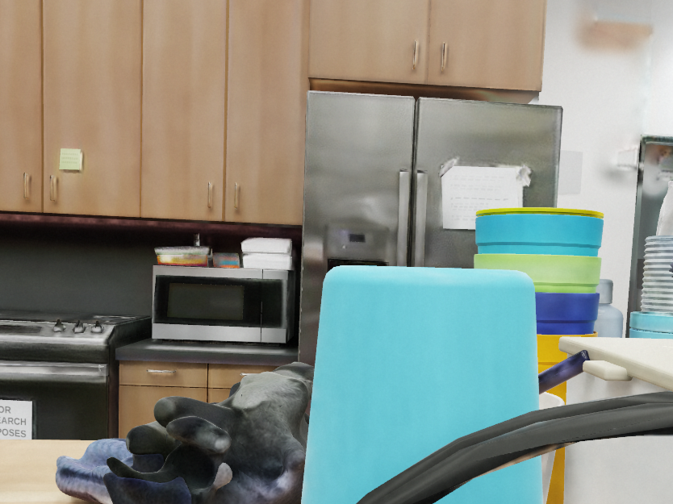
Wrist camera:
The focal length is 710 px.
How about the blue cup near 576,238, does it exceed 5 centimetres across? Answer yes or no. No.
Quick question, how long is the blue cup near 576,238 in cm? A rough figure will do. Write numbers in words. Eight centimetres.
